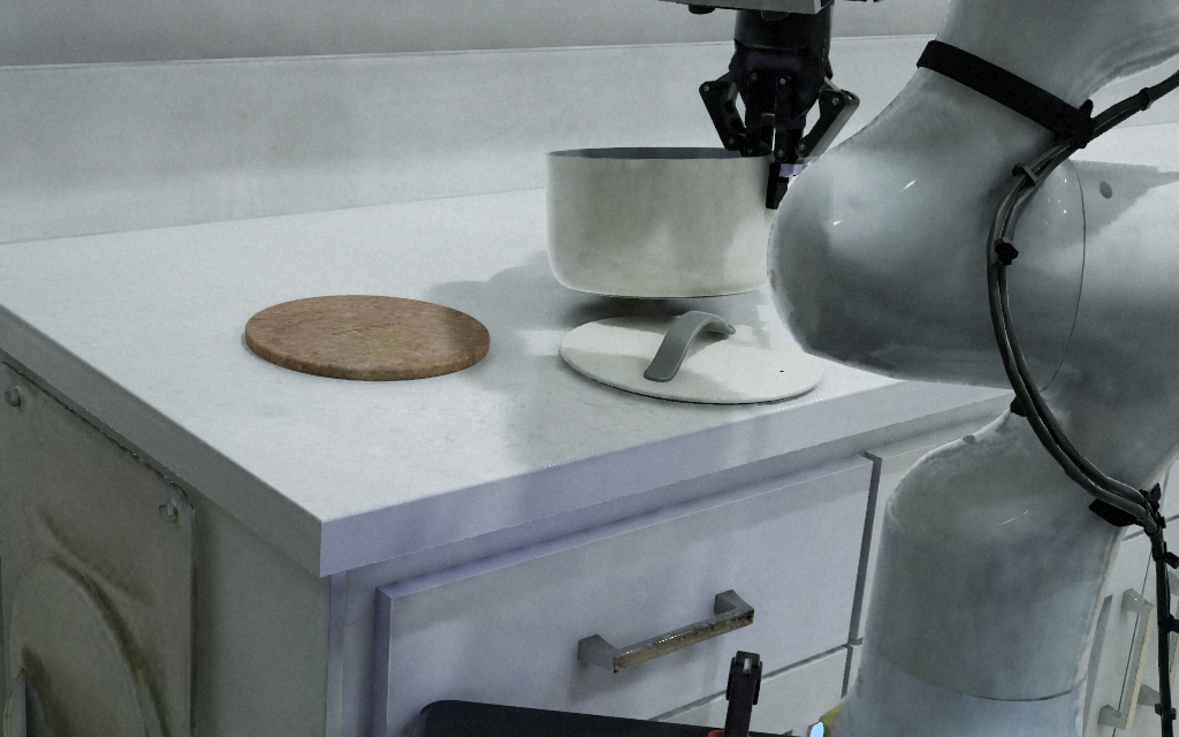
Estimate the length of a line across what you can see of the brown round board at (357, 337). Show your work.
Real size ≈ 18.2 cm
Endpoints: (245, 337), (490, 337)
Size in pixels = 490 - 245 = 245 px
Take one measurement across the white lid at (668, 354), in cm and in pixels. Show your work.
Real size ≈ 20.0 cm
Endpoints: (560, 347), (821, 366)
Size in pixels = √((821 - 560)² + (366 - 347)²) = 262 px
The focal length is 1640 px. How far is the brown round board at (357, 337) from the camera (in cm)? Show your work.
Distance = focal length × real size / size in pixels = 1640 × 18.2 / 245 = 121.8 cm
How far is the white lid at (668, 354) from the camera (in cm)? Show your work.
Distance = focal length × real size / size in pixels = 1640 × 20.0 / 262 = 125.2 cm
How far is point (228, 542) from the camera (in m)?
1.095
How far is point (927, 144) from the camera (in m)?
0.709
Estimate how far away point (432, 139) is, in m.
1.694
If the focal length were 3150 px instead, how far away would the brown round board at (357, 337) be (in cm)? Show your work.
Distance = focal length × real size / size in pixels = 3150 × 18.2 / 245 = 234.0 cm
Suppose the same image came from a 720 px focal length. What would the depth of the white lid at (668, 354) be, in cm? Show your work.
Distance = focal length × real size / size in pixels = 720 × 20.0 / 262 = 55.0 cm
